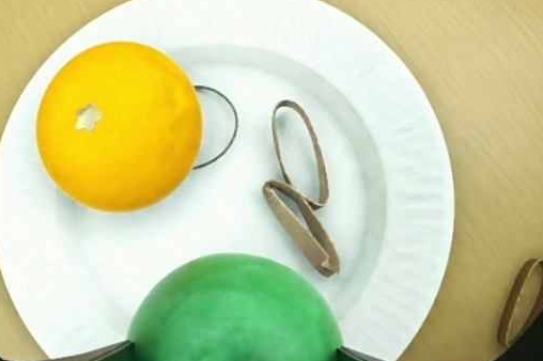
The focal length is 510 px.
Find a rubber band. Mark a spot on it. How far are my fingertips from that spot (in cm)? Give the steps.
Where the fingertips would meet: pixel (231, 356), depth ≈ 15.2 cm
Rubber band: pixel (321, 254), depth ≈ 23.3 cm
Ahead = object depth - fingertip depth = 23.3 - 15.2 = 8.1 cm
Right of the fingertips ≈ 4.2 cm
Down from the fingertips ≈ -1.4 cm
Total distance = √(ahead² + right² + down²) = √(8.1² + 4.2² + (-1.4)²) = 9.2 cm
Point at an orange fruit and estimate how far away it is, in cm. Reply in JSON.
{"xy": [110, 121], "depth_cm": 19.4}
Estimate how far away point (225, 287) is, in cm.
14.9
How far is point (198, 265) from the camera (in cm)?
16.5
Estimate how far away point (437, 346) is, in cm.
23.7
